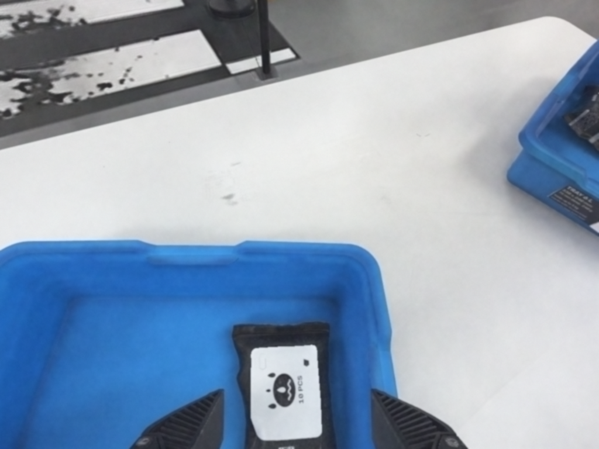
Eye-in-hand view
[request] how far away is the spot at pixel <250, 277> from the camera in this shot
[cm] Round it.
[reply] 28
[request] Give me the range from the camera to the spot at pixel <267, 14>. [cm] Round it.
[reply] 141
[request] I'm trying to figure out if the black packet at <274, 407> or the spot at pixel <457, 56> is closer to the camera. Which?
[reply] black packet at <274, 407>
